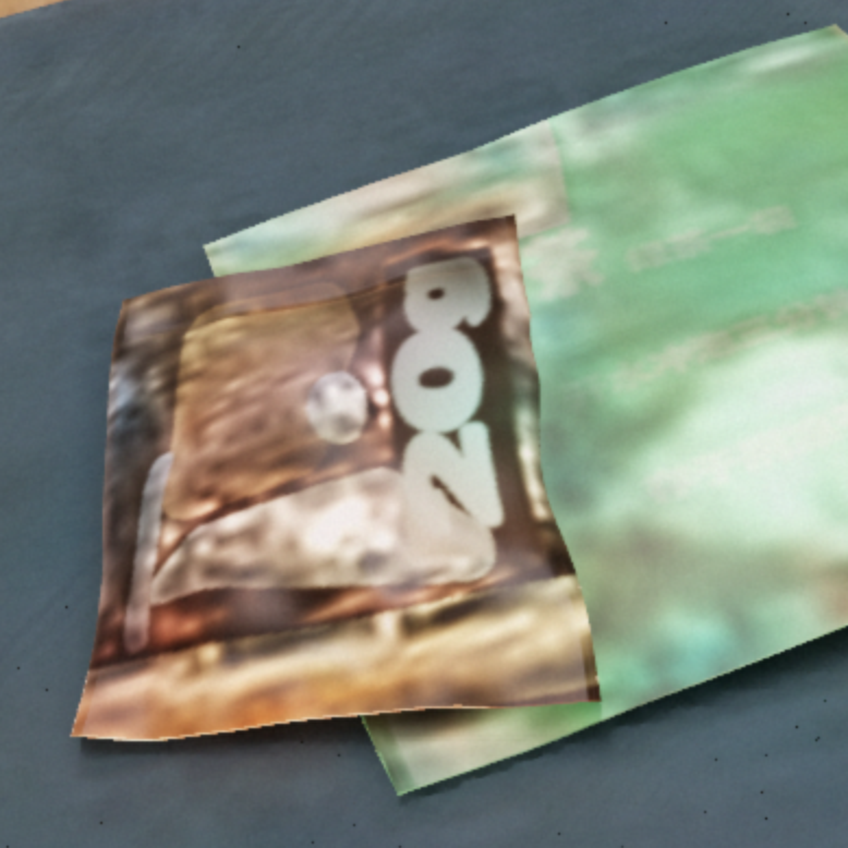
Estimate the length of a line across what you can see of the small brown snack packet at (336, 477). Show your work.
Actual span: about 4.8 cm
Edge pixels: (102, 498), (540, 459)
Span in the image = sqrt((540 - 102)^2 + (498 - 459)^2) = 440 px
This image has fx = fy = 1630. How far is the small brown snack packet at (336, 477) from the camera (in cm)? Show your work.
Distance from the camera = focal length * actual span / span in the image = 1630 * 4.8 / 440 = 17.8 cm
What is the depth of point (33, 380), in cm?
20.5
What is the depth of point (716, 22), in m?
0.24
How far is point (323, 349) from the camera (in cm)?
18.2
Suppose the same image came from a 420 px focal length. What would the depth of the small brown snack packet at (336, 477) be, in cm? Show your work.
Distance from the camera = focal length * actual span / span in the image = 420 * 4.8 / 440 = 4.6 cm
